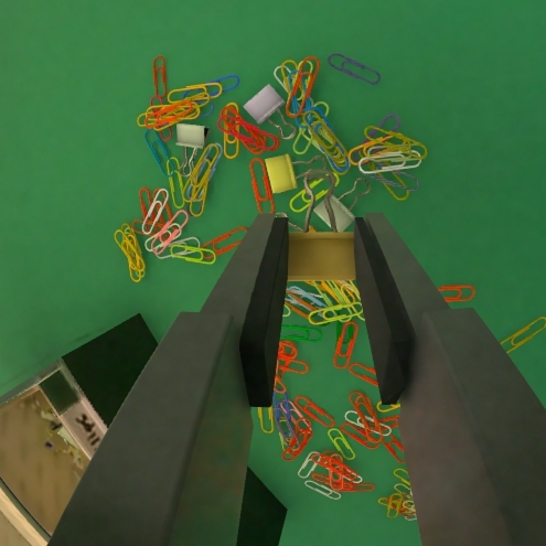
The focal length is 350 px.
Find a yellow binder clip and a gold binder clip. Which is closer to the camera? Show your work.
Yellow binder clip: at (288, 180), depth ≈ 16.0 cm
Gold binder clip: at (312, 255), depth ≈ 8.1 cm
Comparison: 8.1 < 16.0
Closer to the camera: gold binder clip
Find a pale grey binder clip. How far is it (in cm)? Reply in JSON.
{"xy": [196, 139], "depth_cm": 16.4}
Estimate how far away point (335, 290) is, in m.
0.164
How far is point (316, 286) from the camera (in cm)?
16.5
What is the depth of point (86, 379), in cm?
13.2
